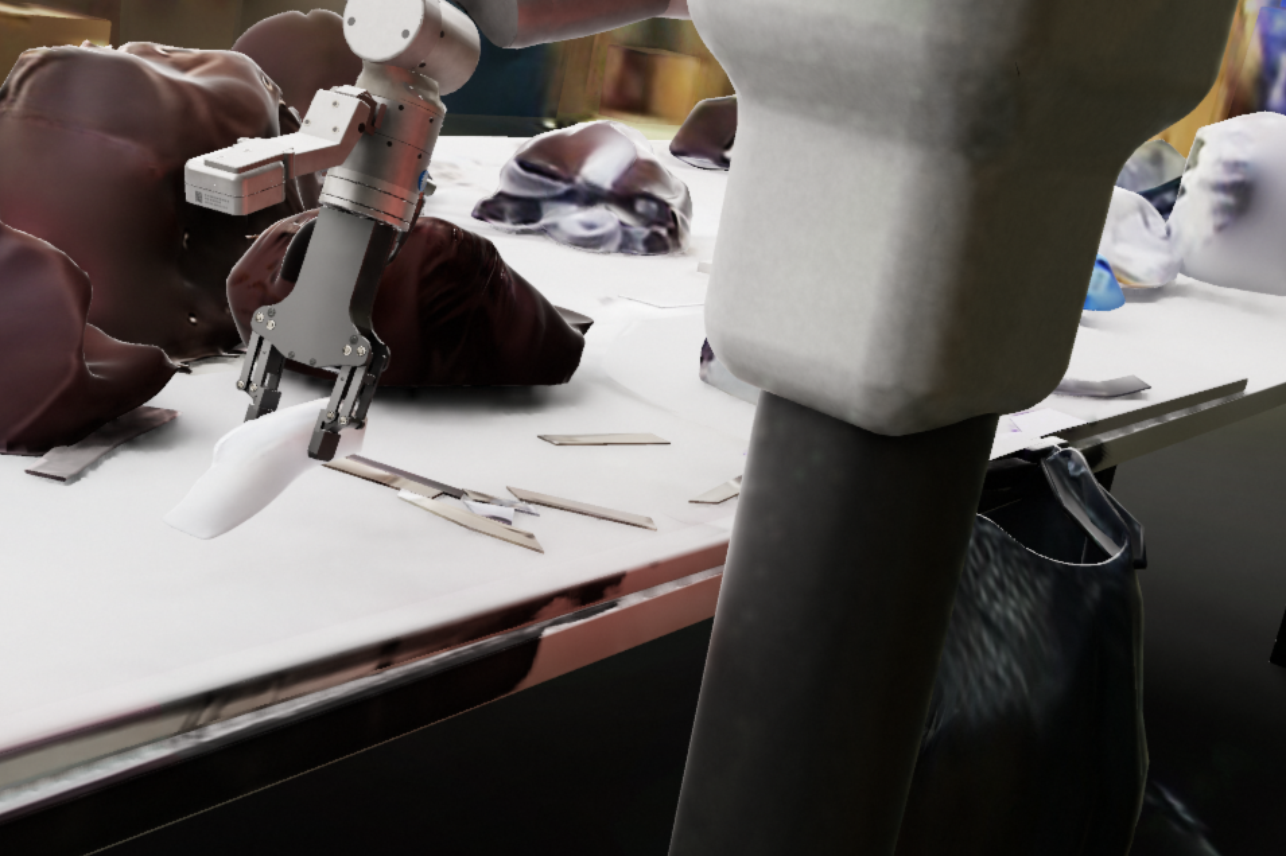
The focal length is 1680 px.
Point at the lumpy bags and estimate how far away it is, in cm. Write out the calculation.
Location: (590, 185)
Opposite edges: (507, 160), (691, 212)
Size in pixels = sqrt((691 - 507)**2 + (212 - 160)**2) = 191 px
True size ~ 27.0 cm
Depth = focal length * true size / size in pixels = 1680 * 27.0 / 191 = 237.5 cm
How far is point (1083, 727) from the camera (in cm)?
140.8
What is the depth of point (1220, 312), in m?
2.629
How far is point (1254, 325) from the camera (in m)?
2.576
